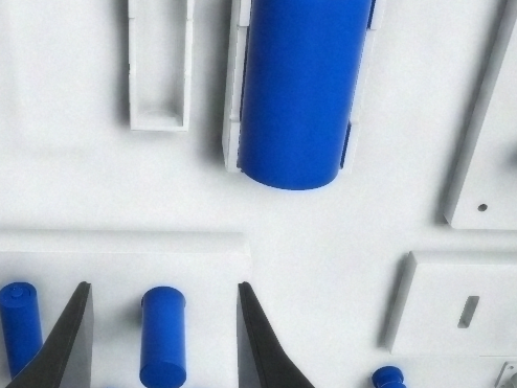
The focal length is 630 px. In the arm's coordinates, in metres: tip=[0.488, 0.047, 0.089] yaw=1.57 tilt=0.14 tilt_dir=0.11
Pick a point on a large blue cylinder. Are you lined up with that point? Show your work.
Large blue cylinder: pixel (313, 15)
Where the gripper would land: (165, 157)
Gap right in the picture ≈ 0.038 m
Gap up in the picture ≈ 0.060 m
Picture right, in the arm's axes = (cos(yaw), sin(yaw)) = (cos(1.57), sin(1.57)) = (0.001, 1.000)
Picture up, in the arm's axes = (-sin(yaw), cos(yaw)) = (-1.000, 0.001)
Move = gap right × picture right + gap up × picture up = 0.038 × (0.001, 1.000) + 0.060 × (-1.000, 0.001) = (-0.060, 0.038) m
New position = tip + move = (0.488, 0.047) + (-0.060, 0.038) = (0.428, 0.085) m
Distance to move = √((-0.060)² + 0.038²) = 0.071 m
Lined up (within 0.02 m)? 0.071 ≥ 0.02, so no
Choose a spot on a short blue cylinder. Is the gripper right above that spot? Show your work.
Short blue cylinder: pixel (166, 327)
Where the gripper would land: (165, 157)
Gap right in the picture ≈ -0.001 m
Gap up in the picture ≈ -0.048 m
Picture right, in the arm's axes = (cos(yaw), sin(yaw)) = (cos(1.57), sin(1.57)) = (0.001, 1.000)
Picture up, in the arm's axes = (-sin(yaw), cos(yaw)) = (-1.000, 0.001)
Move = gap right × picture right + gap up × picture up = -0.001 × (0.001, 1.000) + (-0.048) × (-1.000, 0.001) = (0.048, -0.001) m
New position = tip + move = (0.488, 0.047) + (0.048, -0.001) = (0.536, 0.046) m
Distance to move = √(0.048² + (-0.001)²) = 0.048 m
Lined up (within 0.02 m)? 0.048 ≥ 0.02, so no
